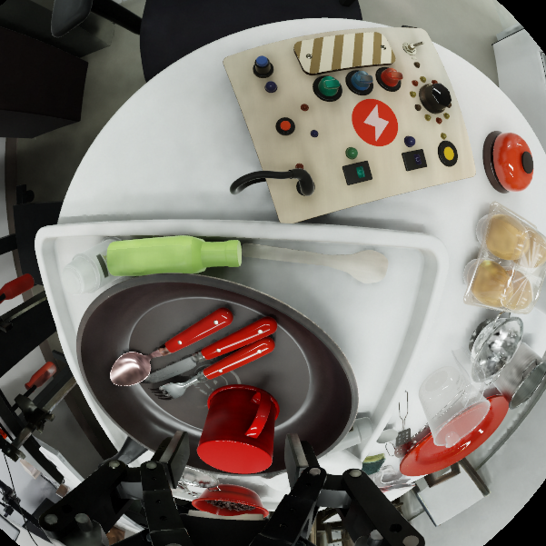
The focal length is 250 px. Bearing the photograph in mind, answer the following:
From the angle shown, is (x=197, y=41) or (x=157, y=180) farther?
(x=197, y=41)

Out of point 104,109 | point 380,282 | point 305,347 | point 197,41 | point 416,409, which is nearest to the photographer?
point 380,282

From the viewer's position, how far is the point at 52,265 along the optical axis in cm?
22.0

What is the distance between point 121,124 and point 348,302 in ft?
0.945

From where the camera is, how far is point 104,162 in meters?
0.197

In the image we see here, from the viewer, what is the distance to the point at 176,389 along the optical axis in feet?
0.854

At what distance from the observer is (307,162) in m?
0.173

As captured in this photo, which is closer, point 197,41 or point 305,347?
point 305,347

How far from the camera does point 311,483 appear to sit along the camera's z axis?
8.3 centimetres

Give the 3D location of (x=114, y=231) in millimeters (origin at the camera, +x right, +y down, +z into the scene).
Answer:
(-142, -38, 192)

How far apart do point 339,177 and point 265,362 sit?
196 mm

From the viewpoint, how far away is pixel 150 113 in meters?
0.182

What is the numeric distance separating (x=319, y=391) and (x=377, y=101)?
294mm

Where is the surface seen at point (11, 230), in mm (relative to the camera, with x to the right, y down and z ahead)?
(-1559, -249, 883)

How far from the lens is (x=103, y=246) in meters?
0.196

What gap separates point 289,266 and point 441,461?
57.7 centimetres

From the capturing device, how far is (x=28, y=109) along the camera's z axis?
17.92 inches
